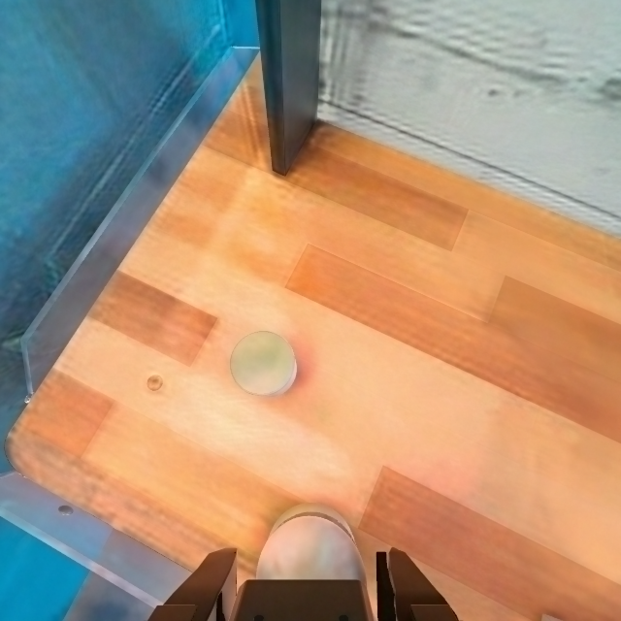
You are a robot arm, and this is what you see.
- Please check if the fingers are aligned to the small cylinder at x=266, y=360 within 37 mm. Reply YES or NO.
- NO
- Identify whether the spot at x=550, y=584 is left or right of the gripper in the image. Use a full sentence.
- The lateral correction needed for the spot at x=550, y=584 is to the right.
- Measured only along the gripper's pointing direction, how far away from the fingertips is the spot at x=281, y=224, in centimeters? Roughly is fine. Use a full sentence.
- The approach-axis offset between the TCP and the spot at x=281, y=224 is 5 cm.
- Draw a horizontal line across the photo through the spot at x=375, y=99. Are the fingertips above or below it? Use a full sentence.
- The fingertips appear below the spot at x=375, y=99 in the photo.
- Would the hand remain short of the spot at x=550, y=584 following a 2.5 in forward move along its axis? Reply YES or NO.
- NO
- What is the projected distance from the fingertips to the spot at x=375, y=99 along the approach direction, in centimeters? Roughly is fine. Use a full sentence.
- Along the gripper's pointing direction, the spot at x=375, y=99 lies ahead of the fingertips by 4 cm.
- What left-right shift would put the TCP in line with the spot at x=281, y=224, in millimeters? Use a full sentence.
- With respect to the gripper tips, the lateral displacement of the spot at x=281, y=224 is 14 mm left.
